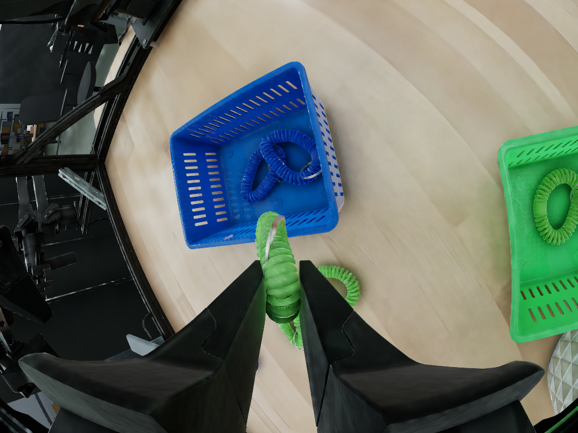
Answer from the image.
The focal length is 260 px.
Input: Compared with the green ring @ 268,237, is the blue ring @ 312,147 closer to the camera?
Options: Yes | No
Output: No
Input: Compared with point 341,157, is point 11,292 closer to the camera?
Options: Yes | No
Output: Yes
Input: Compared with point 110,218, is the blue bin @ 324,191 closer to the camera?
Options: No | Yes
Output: Yes
